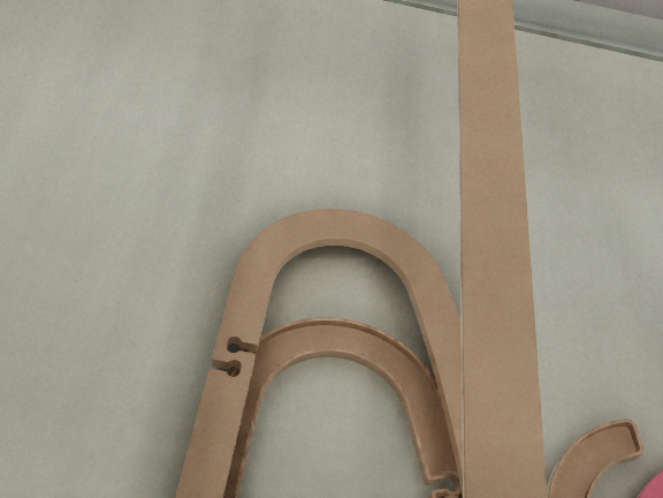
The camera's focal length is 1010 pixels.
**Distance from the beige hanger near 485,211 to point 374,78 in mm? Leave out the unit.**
236

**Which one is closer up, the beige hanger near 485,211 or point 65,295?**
beige hanger near 485,211

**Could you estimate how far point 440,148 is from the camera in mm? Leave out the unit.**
409

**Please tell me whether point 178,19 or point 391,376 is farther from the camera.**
point 178,19

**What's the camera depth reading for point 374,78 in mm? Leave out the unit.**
427

